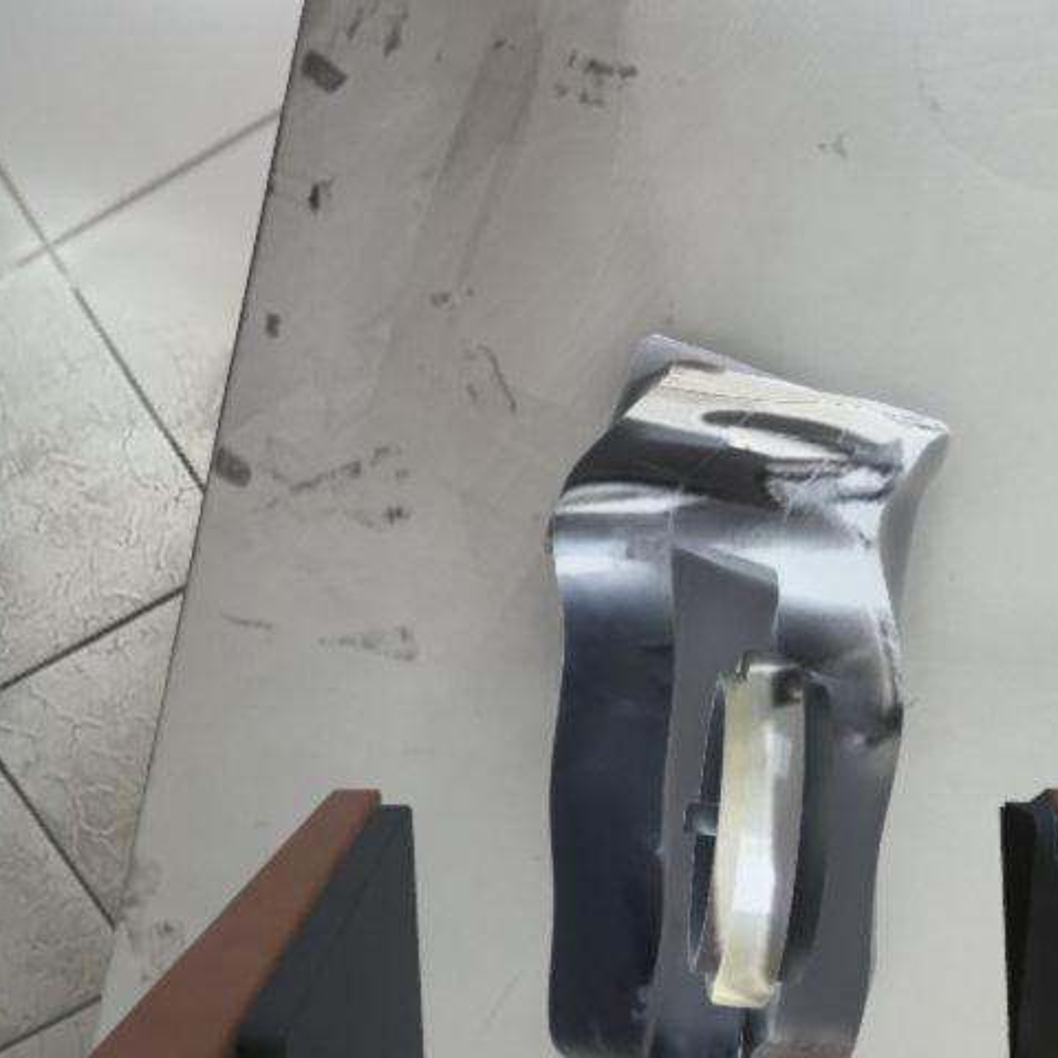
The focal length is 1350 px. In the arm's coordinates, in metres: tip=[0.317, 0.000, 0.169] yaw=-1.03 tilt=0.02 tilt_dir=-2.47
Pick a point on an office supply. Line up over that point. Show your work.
Office supply: at (746, 898)
Where the gripper would land: (712, 485)
Error right in the picture ≈ 0.007 m
Error up in the picture ≈ -0.084 m
Picture right, in the arm's axes = (cos(yaw), sin(yaw)) = (cos(-1.03), sin(-1.03)) = (0.515, -0.857)
Picture up, in the arm's axes = (-sin(yaw), cos(yaw)) = (0.857, 0.515)
Move = error right × picture right + error up × picture up = 0.007 × (0.515, -0.857) + (-0.084) × (0.857, 0.515) = (-0.068, -0.049) m
Goal = tip + move = (0.317, 0.000) + (-0.068, -0.049) = (0.249, -0.049) m
Length of the move = √((-0.068)² + (-0.049)²) = 0.084 m
Lined up before the move (within 0.02 m)? 0.084 ≥ 0.02, so no
